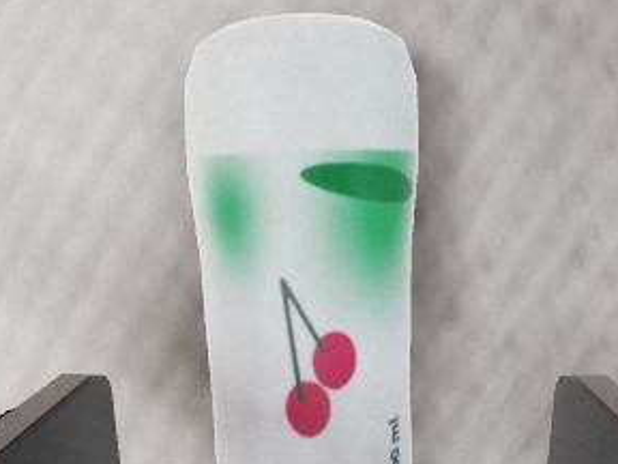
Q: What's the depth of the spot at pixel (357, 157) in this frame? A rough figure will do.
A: 4 inches
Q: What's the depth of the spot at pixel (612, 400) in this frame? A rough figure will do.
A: 3 inches
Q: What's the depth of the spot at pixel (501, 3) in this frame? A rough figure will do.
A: 5 inches
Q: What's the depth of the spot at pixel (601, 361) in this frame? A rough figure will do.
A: 5 inches
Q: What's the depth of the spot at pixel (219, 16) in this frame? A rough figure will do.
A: 5 inches
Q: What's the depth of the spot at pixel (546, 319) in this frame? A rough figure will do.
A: 5 inches
